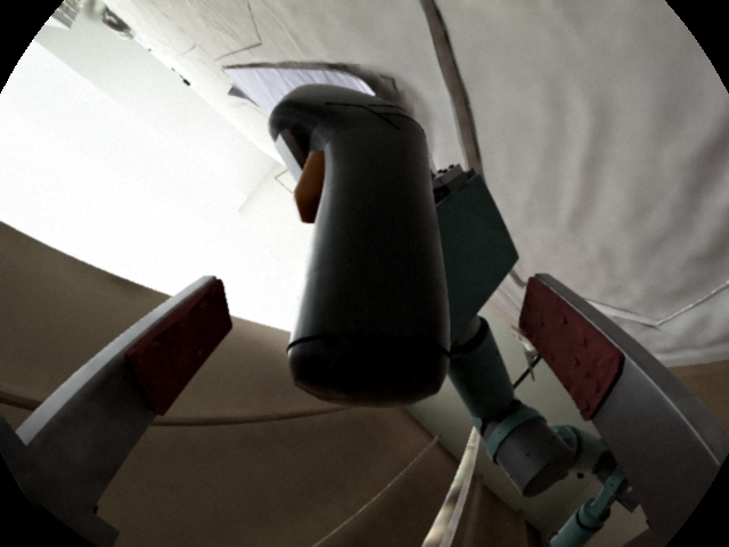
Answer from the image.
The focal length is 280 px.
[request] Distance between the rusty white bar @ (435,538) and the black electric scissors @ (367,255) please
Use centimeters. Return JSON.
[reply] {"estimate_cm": 27.9}
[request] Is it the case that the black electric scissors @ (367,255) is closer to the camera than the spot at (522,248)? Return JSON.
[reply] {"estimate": true}
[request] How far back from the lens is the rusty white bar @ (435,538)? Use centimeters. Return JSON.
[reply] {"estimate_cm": 17.2}
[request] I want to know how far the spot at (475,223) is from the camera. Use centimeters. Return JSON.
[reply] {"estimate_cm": 17.4}
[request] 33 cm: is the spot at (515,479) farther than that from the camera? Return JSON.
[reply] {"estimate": false}
